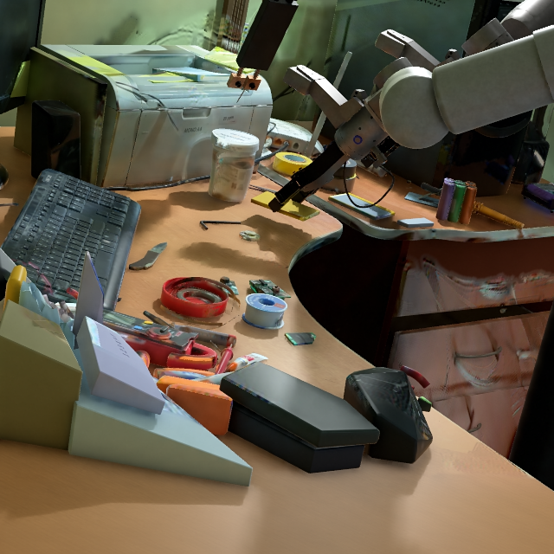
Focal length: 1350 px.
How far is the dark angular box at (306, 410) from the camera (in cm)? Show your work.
Physical size ~ 16.3 cm
Edges: (236, 370), (366, 444)
Size in the image = sqrt((366 - 236)**2 + (444 - 370)**2) = 150 px
Depth = focal length * physical size / size in the image = 1350 * 16.3 / 150 = 146.7 cm
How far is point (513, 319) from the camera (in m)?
2.442
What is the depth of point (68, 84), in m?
2.086
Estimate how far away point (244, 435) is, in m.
1.410
